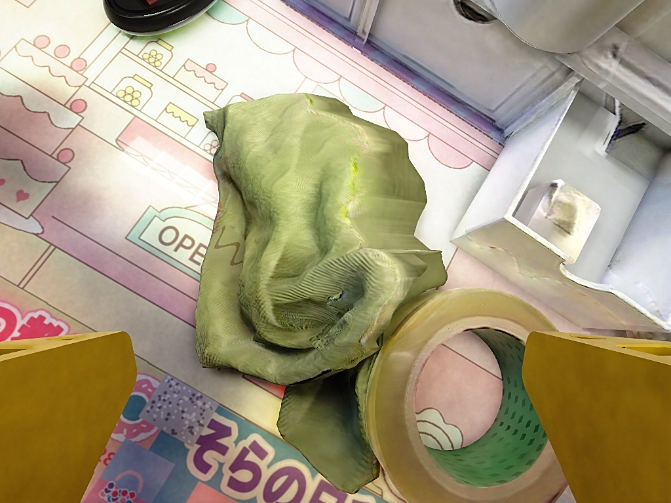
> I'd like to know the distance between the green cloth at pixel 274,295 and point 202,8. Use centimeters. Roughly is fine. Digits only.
19
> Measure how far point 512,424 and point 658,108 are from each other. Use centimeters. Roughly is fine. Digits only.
18
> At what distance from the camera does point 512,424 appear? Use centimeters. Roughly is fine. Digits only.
20
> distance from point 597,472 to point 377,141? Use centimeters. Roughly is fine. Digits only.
18
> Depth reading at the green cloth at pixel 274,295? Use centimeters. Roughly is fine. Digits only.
16
